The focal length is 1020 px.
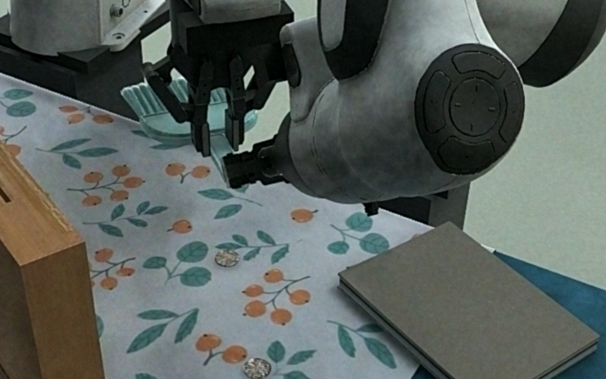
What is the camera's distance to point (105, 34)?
1.355m

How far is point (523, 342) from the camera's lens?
0.926 meters

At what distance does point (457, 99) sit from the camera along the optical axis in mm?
545

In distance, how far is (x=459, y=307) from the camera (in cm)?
96.2

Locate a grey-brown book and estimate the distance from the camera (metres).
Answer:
[488,338], 0.929 metres

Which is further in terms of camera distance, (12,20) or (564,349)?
(12,20)

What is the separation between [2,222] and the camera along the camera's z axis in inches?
28.76

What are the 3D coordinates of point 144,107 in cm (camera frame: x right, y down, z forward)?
(-15.6, -8.1, 102.1)

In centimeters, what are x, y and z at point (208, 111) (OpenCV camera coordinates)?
(-9.3, -7.7, 101.7)

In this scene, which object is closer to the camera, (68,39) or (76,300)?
(76,300)

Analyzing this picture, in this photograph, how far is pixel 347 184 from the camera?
650mm

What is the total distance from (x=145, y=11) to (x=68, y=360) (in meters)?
0.758

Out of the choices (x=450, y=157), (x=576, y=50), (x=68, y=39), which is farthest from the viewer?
(x=68, y=39)

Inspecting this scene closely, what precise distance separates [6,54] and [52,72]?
0.252 feet

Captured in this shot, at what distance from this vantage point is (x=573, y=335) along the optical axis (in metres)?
0.936

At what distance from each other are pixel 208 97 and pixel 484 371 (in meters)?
0.348

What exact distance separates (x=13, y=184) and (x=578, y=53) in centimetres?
41.8

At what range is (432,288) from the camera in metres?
0.983
